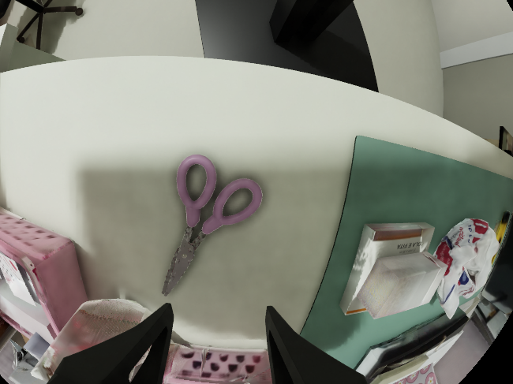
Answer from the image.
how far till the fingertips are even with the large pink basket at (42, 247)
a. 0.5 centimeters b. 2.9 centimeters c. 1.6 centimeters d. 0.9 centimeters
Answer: b.
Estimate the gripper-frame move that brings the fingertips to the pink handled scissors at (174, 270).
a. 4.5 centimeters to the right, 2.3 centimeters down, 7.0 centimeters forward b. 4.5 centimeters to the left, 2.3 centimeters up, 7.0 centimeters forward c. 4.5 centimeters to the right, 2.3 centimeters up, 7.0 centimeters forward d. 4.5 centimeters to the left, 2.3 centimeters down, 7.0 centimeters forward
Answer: d.
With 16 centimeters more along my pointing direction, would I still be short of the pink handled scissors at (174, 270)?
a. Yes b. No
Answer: b.
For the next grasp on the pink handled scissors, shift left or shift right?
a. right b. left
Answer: b.
